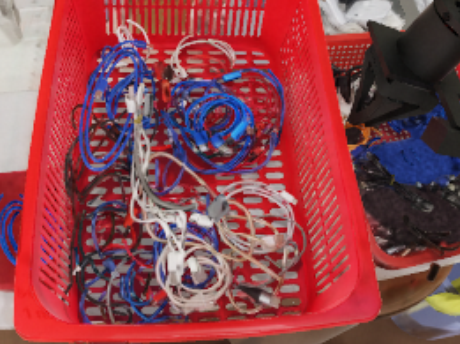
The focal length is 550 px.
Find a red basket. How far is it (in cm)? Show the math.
Position in the image: (69, 48)
Endpoints: (30, 149), (348, 149)
Apparent span = 348 − 30 = 318 px
Real span ≈ 28.0 cm
Depth = focal length × real span ÷ apparent span = 550 × 28.0 ÷ 318 = 48.4 cm
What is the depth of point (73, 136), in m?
0.538
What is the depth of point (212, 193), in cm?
55.8
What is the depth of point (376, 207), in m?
0.519
